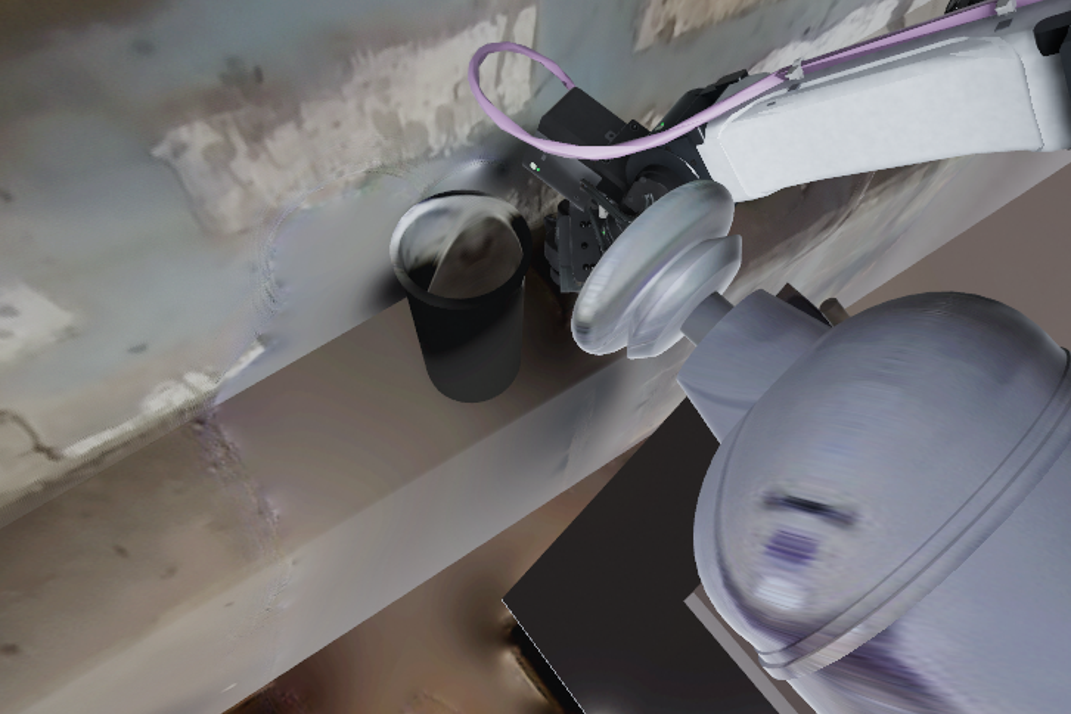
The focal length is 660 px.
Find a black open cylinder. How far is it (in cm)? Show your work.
Pixel: (458, 332)
Endpoints: (407, 296), (523, 296)
Span in pixels = 523 - 407 = 116 px
Actual span ≈ 9.7 cm
Depth = focal length · actual span / span in pixels = 660 · 9.7 / 116 = 55.2 cm
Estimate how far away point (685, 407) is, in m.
0.450
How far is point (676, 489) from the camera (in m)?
0.423
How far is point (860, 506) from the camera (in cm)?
20.3
